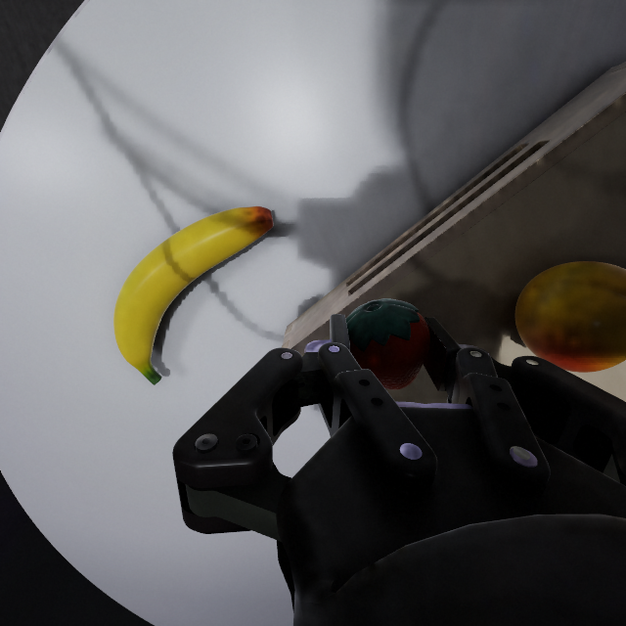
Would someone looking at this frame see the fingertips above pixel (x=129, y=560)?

Yes.

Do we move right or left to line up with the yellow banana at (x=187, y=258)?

That's left.

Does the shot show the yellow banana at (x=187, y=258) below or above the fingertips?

The yellow banana at (x=187, y=258) appears above the fingertips in the shot.

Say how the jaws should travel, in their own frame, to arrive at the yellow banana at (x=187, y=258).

Shift 4.9 inches to the left, 1.0 inches up and 2.5 inches forward.

